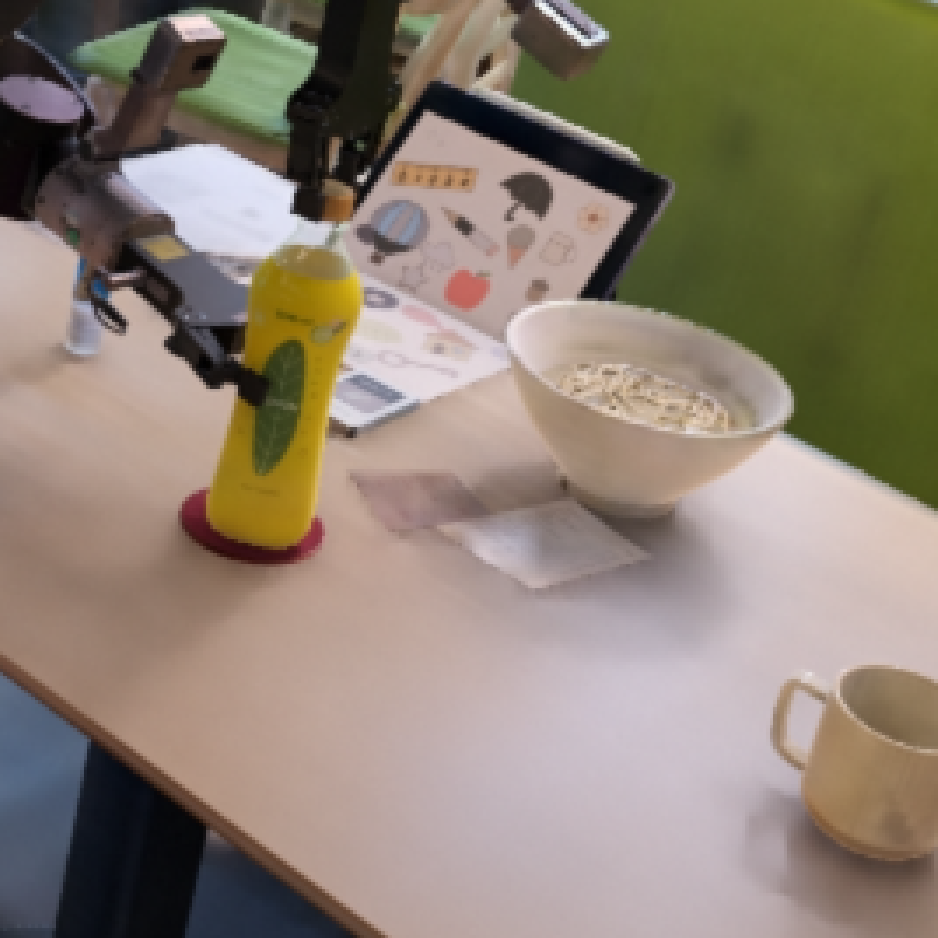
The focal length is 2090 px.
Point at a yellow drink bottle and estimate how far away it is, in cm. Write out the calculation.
Position in the image: (299, 344)
Endpoints: (256, 545), (321, 221)
Apparent span = sqrt((321 - 256)^2 + (545 - 221)^2) = 330 px
True span: about 21.0 cm
Depth = focal length * true span / apparent span = 2090 * 21.0 / 330 = 133.0 cm
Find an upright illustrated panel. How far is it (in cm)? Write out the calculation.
Position in the image: (460, 232)
Endpoints: (443, 310), (521, 154)
Apparent span = sqrt((521 - 443)^2 + (310 - 154)^2) = 174 px
True span: about 15.1 cm
Depth = focal length * true span / apparent span = 2090 * 15.1 / 174 = 181.4 cm
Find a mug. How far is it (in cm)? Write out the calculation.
Position in the image: (883, 792)
Endpoints: (837, 839), (899, 665)
Apparent span = sqrt((899 - 837)^2 + (839 - 665)^2) = 185 px
True span: about 10.6 cm
Depth = focal length * true span / apparent span = 2090 * 10.6 / 185 = 119.8 cm
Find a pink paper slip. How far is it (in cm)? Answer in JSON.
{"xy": [418, 491], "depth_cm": 141.2}
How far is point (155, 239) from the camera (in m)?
1.332
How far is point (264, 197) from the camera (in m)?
1.847
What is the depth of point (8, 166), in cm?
136.0
